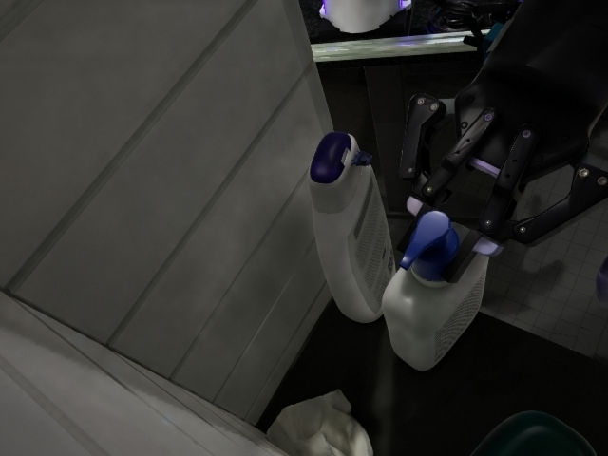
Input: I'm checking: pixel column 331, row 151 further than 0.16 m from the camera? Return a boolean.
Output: True
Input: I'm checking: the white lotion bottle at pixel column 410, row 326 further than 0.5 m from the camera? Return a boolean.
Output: False
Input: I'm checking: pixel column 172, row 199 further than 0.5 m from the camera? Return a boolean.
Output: False
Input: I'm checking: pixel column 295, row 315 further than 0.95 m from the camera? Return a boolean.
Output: False
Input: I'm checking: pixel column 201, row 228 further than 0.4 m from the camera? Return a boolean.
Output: False
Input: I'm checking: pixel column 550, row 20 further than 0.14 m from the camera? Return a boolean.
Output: True
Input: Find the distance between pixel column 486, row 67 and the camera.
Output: 0.300 m
